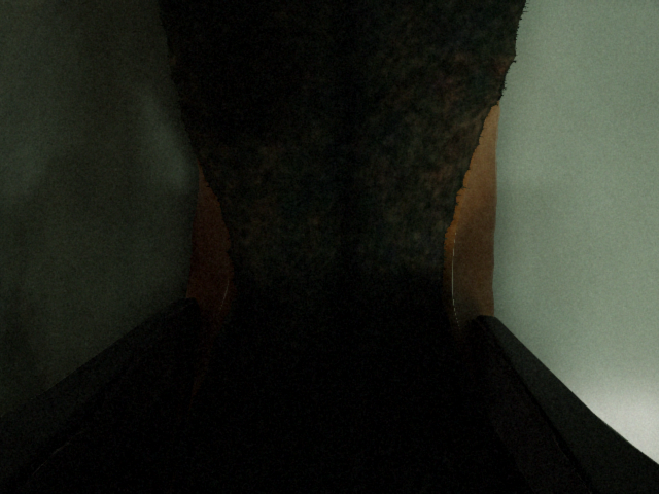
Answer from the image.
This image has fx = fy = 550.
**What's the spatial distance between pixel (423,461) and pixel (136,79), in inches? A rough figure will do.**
Approximately 3 inches.

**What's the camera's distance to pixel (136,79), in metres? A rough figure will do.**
Approximately 0.10 metres.

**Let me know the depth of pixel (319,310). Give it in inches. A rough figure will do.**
Approximately 3 inches.

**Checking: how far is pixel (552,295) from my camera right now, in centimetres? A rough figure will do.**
Approximately 10 centimetres.

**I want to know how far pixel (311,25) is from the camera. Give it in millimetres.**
Approximately 74 millimetres.

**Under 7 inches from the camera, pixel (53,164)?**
Yes.

